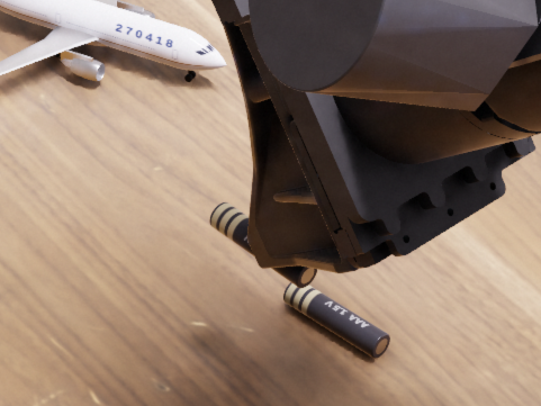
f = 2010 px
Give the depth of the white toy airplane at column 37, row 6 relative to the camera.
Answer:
34.1 inches.
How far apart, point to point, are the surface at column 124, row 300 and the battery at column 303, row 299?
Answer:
2.6 inches.
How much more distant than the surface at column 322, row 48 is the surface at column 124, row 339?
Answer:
9.8 inches.
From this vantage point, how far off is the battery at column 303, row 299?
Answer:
29.0 inches.
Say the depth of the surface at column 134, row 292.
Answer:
29.6 inches.
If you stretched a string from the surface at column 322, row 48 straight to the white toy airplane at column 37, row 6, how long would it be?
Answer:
15.8 inches.
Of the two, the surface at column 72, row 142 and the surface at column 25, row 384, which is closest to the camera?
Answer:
The surface at column 25, row 384.
